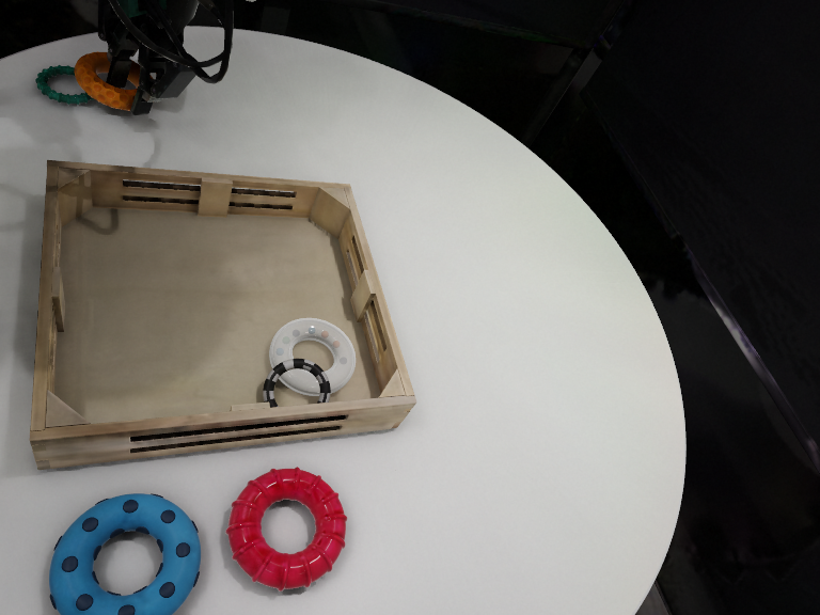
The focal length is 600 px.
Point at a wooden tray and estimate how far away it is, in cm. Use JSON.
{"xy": [220, 263], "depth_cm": 62.5}
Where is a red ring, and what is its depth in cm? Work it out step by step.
Position in the image: (256, 564)
Opposite edges: (277, 469), (296, 588)
Span in the image = √((296 - 277)² + (588 - 469)²) = 121 px
Real span ≈ 9.0 cm
Depth = focal length × real span / span in the image = 600 × 9.0 / 121 = 44.6 cm
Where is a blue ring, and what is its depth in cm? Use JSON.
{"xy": [176, 576], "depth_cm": 42.2}
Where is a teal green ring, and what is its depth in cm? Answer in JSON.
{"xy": [77, 99], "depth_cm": 68.2}
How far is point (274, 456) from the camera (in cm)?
52.6
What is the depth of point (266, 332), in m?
0.59
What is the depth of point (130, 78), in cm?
72.8
